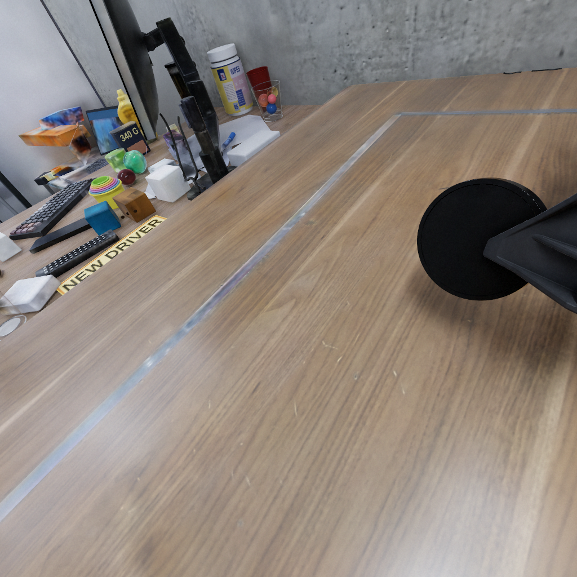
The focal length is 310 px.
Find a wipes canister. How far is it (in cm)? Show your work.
Pixel: (218, 58)
Endpoints: (216, 85), (245, 76)
Size in pixels = √((245 - 216)² + (85 - 76)²) = 30 px
Physical size ≈ 11.2 cm
Depth = focal length · physical size / size in pixels = 310 · 11.2 / 30 = 115.7 cm
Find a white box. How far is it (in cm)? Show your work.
Pixel: (163, 183)
Endpoints: (159, 167), (178, 198)
Size in pixels = √((178 - 159)² + (198 - 167)²) = 36 px
Physical size ≈ 9.2 cm
Depth = focal length · physical size / size in pixels = 310 · 9.2 / 36 = 79.2 cm
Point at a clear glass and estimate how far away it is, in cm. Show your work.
Pixel: (267, 102)
Endpoints: (264, 82), (277, 119)
Size in pixels = √((277 - 264)² + (119 - 82)²) = 39 px
Physical size ≈ 13.3 cm
Depth = focal length · physical size / size in pixels = 310 · 13.3 / 39 = 105.7 cm
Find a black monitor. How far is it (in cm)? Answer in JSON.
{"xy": [140, 86], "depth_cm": 76.1}
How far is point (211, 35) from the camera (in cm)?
113.4
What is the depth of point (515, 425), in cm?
23.4
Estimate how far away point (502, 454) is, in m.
0.223
